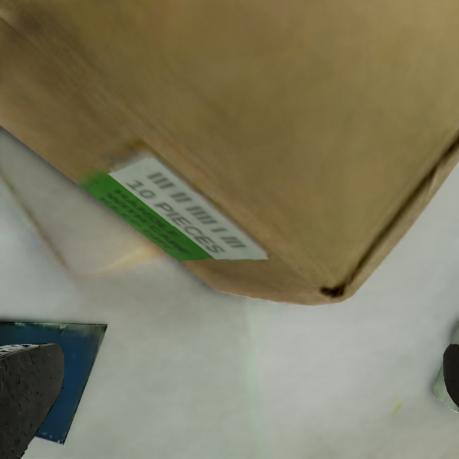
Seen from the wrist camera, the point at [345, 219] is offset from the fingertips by 30 mm right.
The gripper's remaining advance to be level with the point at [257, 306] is 98 mm.
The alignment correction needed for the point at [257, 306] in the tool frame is 7 mm right and 10 mm down.
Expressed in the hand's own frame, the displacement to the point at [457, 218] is 112 mm right, 30 mm up and 128 mm forward.
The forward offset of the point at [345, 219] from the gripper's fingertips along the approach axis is 16 mm.
